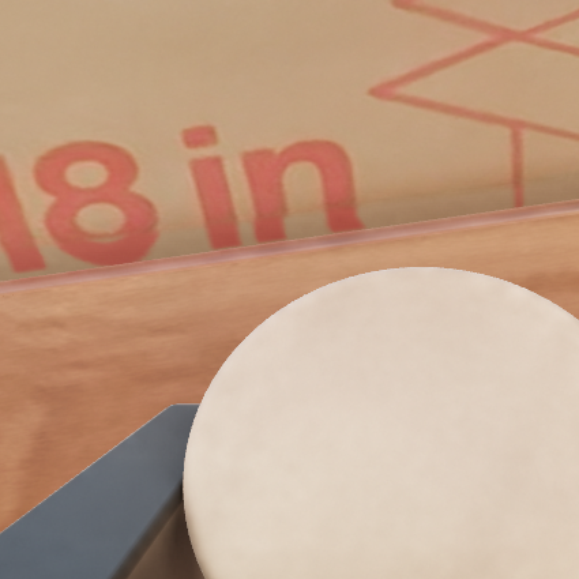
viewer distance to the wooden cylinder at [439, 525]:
9 cm
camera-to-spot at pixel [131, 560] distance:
9 cm
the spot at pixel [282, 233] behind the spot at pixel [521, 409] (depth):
22 cm
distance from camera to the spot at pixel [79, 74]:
28 cm
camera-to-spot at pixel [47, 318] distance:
29 cm
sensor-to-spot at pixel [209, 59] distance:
27 cm
